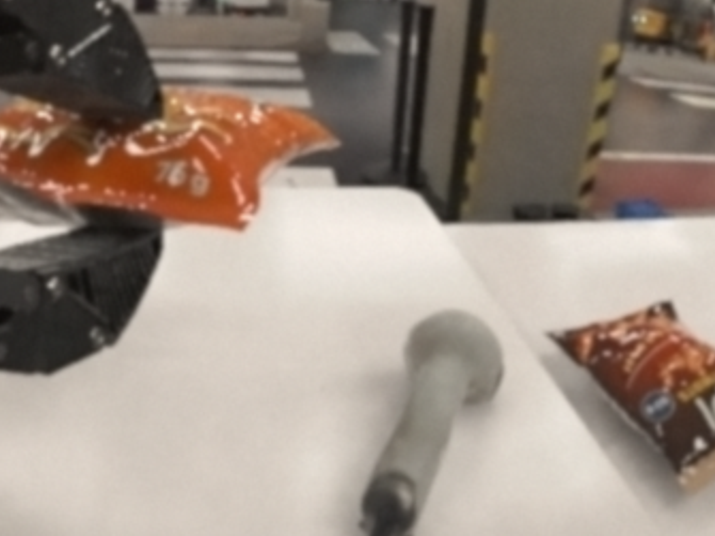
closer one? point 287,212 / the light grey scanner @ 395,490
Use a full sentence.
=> Point 287,212 and the light grey scanner @ 395,490 differ in depth, and the closer of them is the light grey scanner @ 395,490.
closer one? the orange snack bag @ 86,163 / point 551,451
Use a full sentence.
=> The orange snack bag @ 86,163 and point 551,451 differ in depth, and the closer of them is the orange snack bag @ 86,163.
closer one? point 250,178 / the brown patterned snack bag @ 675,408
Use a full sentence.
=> Point 250,178 and the brown patterned snack bag @ 675,408 differ in depth, and the closer of them is point 250,178.
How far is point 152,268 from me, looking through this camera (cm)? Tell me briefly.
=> In camera coordinates, point 152,268 has a depth of 18.2 centimetres.
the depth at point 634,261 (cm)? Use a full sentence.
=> Relative to the camera, point 634,261 sits at a depth of 71.6 centimetres.
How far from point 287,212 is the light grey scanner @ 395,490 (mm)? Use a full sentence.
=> The Euclidean distance from the light grey scanner @ 395,490 to point 287,212 measures 447 millimetres.
